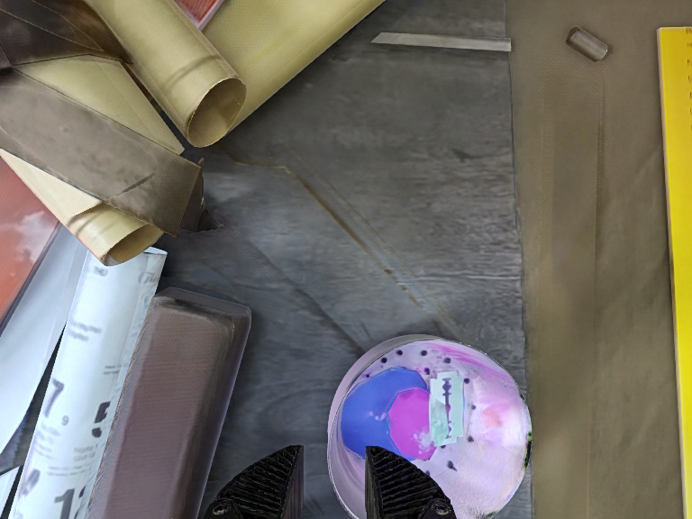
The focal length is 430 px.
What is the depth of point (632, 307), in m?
0.28
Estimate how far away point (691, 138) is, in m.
0.28
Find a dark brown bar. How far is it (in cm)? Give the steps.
Pixel: (215, 332)
Endpoints: (119, 399), (221, 428)
Size in the image = sqrt((221 - 119)^2 + (428 - 399)^2) = 106 px
True size: about 4.8 cm
Depth = focal length * true size / size in the image = 430 * 4.8 / 106 = 19.5 cm
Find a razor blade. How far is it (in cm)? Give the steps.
Pixel: (445, 386)
Endpoints: (446, 371), (446, 444)
Size in the image = 444 - 371 = 73 px
True size: about 4.3 cm
Depth = focal length * true size / size in the image = 430 * 4.3 / 73 = 25.3 cm
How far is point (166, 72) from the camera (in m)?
0.16
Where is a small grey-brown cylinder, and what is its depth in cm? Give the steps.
Pixel: (577, 34)
Endpoints: (568, 33), (603, 55)
Size in the image = sqrt((603 - 568)^2 + (55 - 33)^2) = 41 px
True size: about 2.5 cm
Depth = focal length * true size / size in the image = 430 * 2.5 / 41 = 26.2 cm
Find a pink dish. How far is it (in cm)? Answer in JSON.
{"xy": [473, 479], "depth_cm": 24.2}
